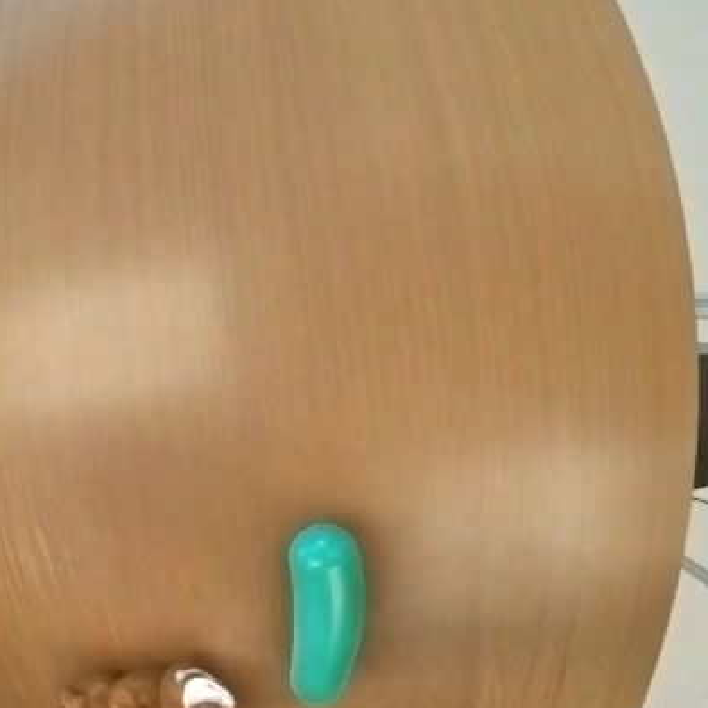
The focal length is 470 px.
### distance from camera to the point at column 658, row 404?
16.3 cm

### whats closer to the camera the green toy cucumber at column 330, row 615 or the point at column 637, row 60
the green toy cucumber at column 330, row 615

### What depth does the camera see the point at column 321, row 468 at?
15.2 cm

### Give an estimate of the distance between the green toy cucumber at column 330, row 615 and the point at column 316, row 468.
4.9 cm

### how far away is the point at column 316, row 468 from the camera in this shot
15.2 cm

